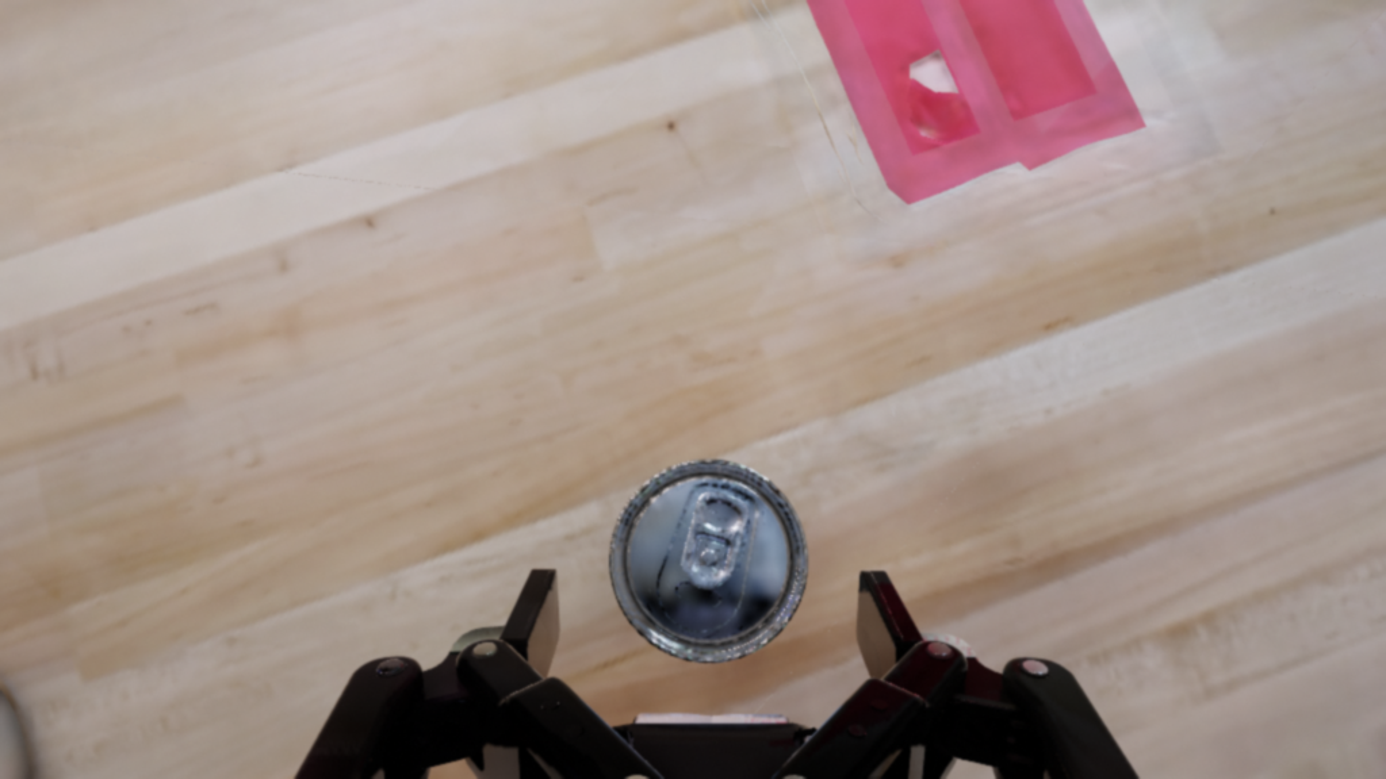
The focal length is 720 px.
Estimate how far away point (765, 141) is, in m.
0.351
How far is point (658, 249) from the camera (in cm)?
34.1
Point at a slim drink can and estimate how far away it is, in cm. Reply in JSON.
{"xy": [684, 559], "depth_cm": 18.6}
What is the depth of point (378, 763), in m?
0.131
